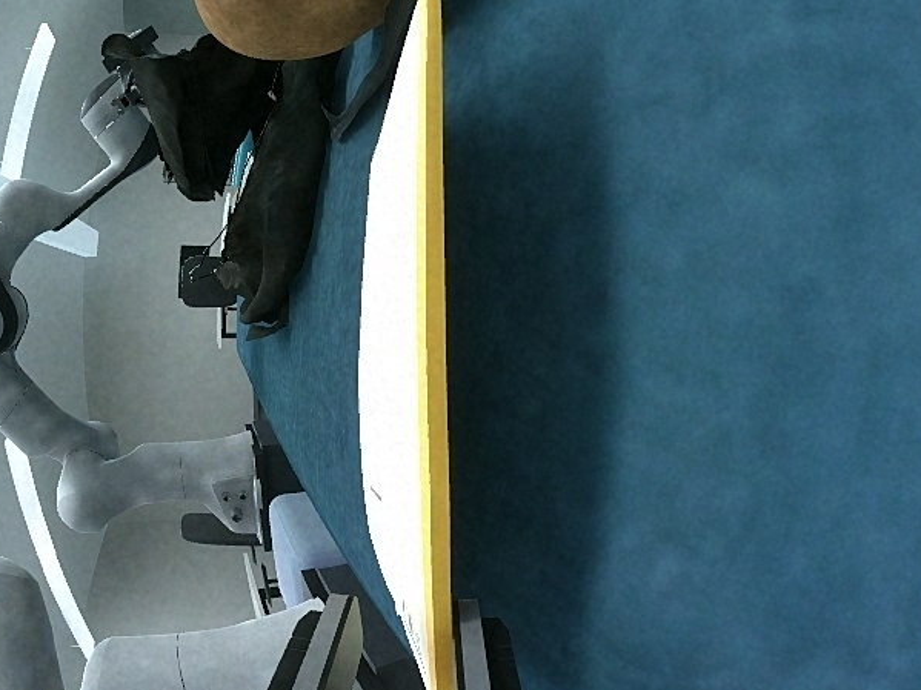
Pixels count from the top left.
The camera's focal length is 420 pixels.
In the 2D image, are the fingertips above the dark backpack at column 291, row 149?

no

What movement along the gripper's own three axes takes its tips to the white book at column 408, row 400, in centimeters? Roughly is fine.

right 0, up 6, forward 2

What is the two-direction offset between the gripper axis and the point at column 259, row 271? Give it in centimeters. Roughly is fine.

left 16, up 11

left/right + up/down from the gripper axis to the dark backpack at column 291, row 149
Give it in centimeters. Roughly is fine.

left 11, up 20

